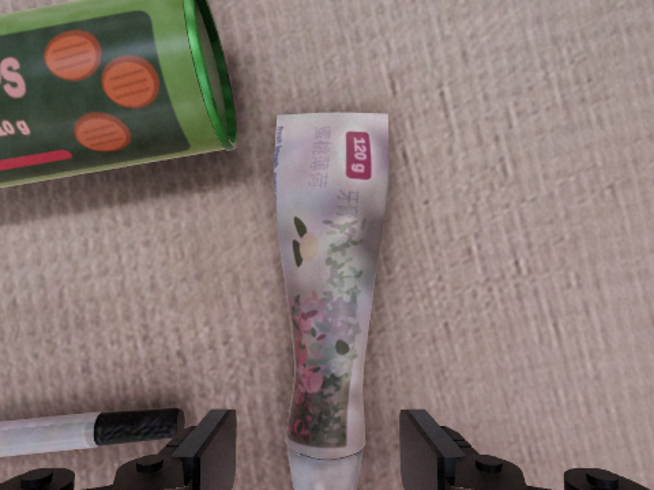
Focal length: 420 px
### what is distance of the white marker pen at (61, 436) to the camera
18.6 cm.

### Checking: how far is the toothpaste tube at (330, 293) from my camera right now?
17.3 cm.

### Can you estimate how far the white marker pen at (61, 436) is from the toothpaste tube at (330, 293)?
13.9 cm.

